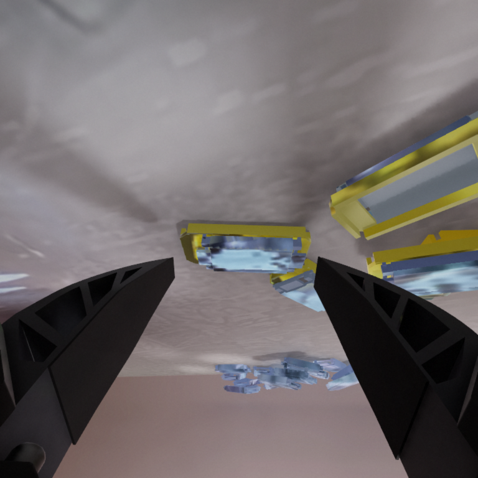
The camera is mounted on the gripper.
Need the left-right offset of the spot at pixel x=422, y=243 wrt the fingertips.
87 millimetres right
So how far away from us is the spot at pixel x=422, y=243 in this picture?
135 millimetres
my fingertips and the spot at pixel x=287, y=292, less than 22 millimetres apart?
no
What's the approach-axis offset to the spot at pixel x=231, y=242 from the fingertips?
6 millimetres
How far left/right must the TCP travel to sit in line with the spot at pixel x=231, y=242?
6 millimetres left
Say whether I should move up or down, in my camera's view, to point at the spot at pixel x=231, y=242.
up
